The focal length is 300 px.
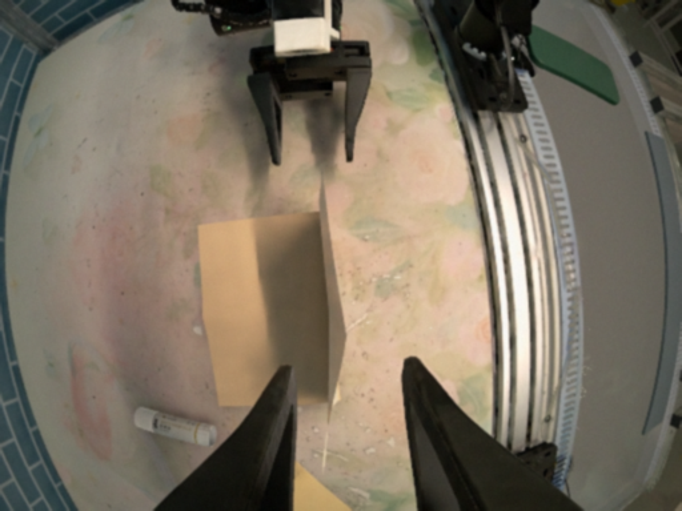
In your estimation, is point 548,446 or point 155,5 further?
point 155,5

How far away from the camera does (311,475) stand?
0.270 meters

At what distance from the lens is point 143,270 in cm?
27.8

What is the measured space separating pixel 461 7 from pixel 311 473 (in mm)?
602

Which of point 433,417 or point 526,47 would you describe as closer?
point 433,417

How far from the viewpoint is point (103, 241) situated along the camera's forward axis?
0.278 meters

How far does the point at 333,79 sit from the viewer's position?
242 mm

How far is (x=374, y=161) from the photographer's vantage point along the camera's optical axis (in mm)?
289

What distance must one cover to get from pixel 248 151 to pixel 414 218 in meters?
0.183

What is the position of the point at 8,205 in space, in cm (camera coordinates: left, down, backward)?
(55.9, -8.4, -27.4)

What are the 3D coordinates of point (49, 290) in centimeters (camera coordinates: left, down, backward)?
(39.9, 4.8, -27.2)

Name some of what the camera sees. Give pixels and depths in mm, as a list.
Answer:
- white glue stick (207, 434): 249 mm
- green rectangular slab (553, 53): 292 mm
- brown folded paper (265, 272): 277 mm

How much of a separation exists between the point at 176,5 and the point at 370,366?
395 mm

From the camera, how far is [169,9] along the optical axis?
0.295m

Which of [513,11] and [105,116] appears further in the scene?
[105,116]

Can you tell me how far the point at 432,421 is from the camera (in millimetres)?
65

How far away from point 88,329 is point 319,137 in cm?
36.0

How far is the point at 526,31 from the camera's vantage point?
0.201 metres
